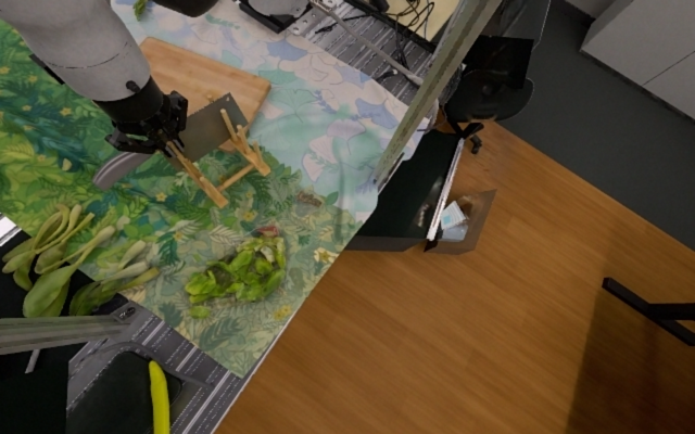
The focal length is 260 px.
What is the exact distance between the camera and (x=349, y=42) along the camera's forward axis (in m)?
0.816

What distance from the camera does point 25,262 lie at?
473 millimetres

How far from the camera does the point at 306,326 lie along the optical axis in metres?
1.216

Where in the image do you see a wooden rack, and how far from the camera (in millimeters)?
(190, 166), 459 millimeters

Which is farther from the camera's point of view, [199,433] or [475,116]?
[475,116]

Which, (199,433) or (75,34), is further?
(199,433)

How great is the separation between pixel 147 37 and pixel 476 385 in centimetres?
182.6

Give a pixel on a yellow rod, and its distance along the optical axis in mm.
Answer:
(159,404), 428 mm

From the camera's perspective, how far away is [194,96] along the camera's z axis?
0.639 meters

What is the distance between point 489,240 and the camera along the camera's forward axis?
153.1 cm

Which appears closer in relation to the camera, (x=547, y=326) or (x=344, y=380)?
(x=344, y=380)

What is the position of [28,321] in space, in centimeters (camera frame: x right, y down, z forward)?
(-39.5, 13.0, 31.9)

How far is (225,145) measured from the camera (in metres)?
0.610

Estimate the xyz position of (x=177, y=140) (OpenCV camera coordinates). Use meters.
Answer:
(-0.301, -0.136, 0.456)

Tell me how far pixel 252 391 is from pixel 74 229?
93.9 centimetres

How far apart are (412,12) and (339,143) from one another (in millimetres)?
691

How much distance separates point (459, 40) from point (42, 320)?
24.67 inches

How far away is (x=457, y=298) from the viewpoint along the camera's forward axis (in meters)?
1.382

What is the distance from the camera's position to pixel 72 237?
511 millimetres

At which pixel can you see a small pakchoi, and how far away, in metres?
(50, 256), 0.488 metres
